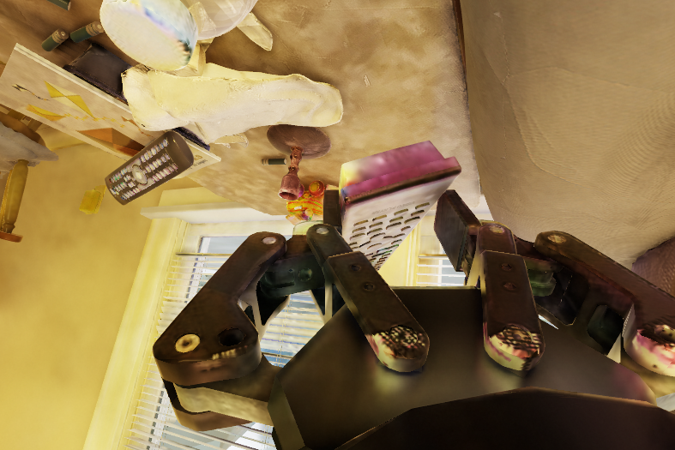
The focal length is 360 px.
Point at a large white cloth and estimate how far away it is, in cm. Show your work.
Pixel: (280, 97)
Opposite edges: (124, 71), (340, 120)
Size in the image = sqrt((340 - 124)**2 + (120 - 71)**2) = 221 px
Real size ~ 23.3 cm
Distance = focal length * real size / size in the image = 360 * 23.3 / 221 = 38.0 cm
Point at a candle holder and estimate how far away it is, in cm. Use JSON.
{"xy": [300, 145], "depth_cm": 50.8}
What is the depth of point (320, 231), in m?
0.127
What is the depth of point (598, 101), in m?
0.181
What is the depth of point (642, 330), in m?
0.087
